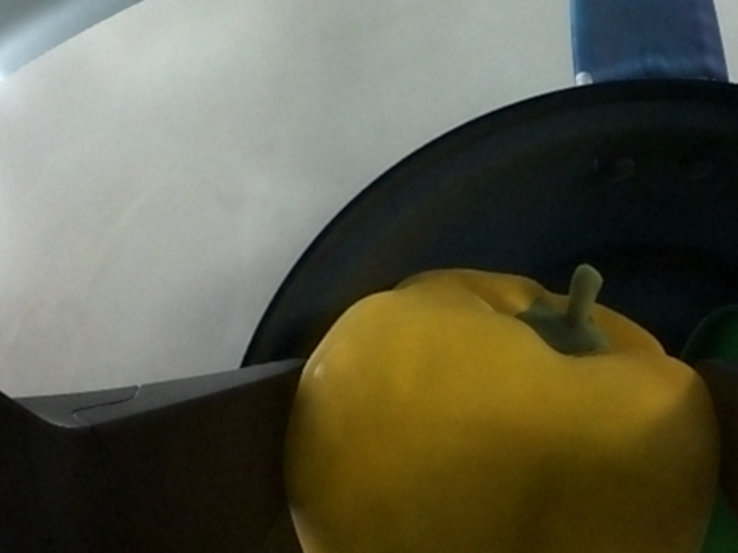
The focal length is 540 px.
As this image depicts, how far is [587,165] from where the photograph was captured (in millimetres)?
113

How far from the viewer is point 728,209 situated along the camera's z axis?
118 millimetres

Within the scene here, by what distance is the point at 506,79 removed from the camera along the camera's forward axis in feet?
0.67

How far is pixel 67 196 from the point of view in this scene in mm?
283

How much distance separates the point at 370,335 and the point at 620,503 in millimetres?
40

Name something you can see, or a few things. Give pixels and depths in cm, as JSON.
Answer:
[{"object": "yellow bell pepper", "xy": [540, 484], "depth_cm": 6.4}]

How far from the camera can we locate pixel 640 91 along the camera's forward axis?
9.3cm

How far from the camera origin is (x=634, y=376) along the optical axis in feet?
0.22

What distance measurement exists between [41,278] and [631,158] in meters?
0.30

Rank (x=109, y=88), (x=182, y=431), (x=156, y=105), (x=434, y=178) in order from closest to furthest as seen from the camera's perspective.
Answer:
(x=182, y=431)
(x=434, y=178)
(x=156, y=105)
(x=109, y=88)

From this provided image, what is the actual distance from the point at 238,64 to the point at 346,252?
19.6 centimetres

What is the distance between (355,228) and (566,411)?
0.06 metres

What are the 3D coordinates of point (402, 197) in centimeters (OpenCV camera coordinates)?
(0.7, -1.6, 10.9)

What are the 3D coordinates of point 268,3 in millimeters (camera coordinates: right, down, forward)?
(-63, -149, 274)

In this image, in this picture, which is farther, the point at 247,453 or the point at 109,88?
the point at 109,88

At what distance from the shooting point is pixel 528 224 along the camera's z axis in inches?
5.35

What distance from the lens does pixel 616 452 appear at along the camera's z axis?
2.37 inches

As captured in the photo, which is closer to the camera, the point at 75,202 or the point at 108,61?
the point at 75,202
